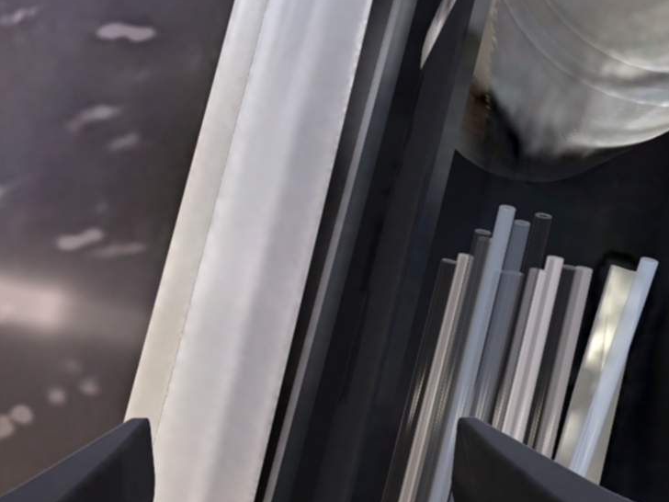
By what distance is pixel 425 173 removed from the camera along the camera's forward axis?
0.168 metres

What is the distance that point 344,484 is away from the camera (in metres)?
0.166

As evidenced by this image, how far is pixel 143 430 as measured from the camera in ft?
0.312

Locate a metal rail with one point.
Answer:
[306,125]

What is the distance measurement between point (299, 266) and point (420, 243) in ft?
0.286

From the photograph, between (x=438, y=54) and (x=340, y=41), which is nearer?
(x=438, y=54)

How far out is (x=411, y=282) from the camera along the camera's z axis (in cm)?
15.3

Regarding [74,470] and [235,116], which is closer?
[74,470]

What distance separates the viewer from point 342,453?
0.613 feet

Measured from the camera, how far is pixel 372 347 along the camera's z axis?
181 millimetres

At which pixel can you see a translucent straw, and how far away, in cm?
[479,336], 24.1 cm

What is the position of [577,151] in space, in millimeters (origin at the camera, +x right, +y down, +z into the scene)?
(79, -33, 210)

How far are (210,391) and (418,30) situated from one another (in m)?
0.167

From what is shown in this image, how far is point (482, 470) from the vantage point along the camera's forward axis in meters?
0.089

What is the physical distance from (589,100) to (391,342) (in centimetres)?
8.4

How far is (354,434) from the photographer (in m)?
0.172

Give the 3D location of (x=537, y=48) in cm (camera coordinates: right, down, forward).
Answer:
(5.2, -5.2, 16.4)

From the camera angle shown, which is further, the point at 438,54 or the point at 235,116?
the point at 235,116
